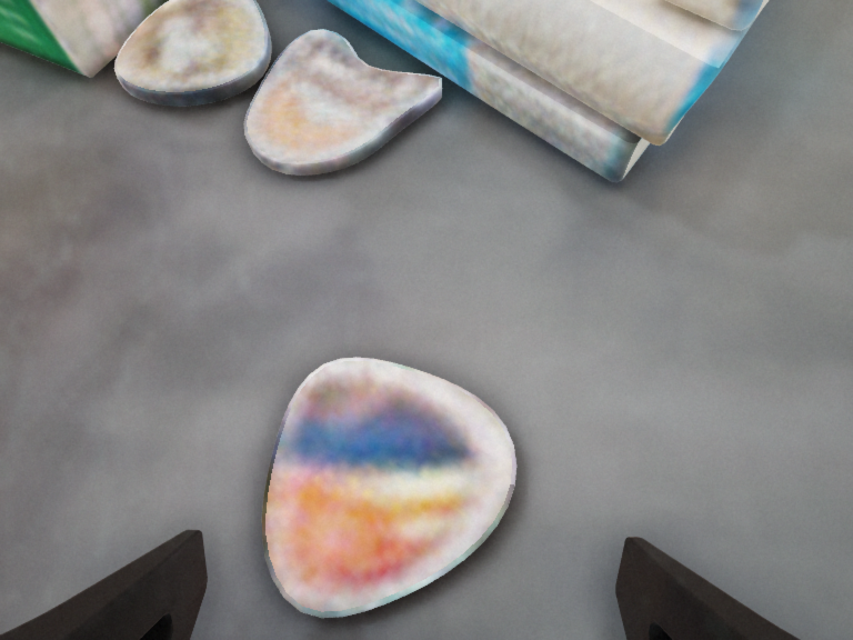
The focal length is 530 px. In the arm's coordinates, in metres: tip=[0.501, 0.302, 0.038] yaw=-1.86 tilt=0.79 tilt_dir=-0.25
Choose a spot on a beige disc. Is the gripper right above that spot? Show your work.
Beige disc: pixel (201, 40)
Where the gripper would land: (414, 562)
Gap right in the picture: about -0.093 m
Gap up in the picture: about 0.183 m
Picture right, in the arm's axes = (cos(yaw), sin(yaw)) = (cos(-1.86), sin(-1.86)) = (-0.285, -0.958)
Picture up, in the arm's axes = (-sin(yaw), cos(yaw)) = (0.958, -0.285)
Move = gap right * picture right + gap up * picture up = -0.093 * (-0.285, -0.958) + 0.183 * (0.958, -0.285) = (0.202, 0.037) m
Target = tip + move = (0.501, 0.302) + (0.202, 0.037) = (0.703, 0.339) m
Distance to move = sqrt(0.202^2 + 0.037^2) = 0.205 m
Lined up (within 0.02 m)? 0.205 >= 0.02, so no
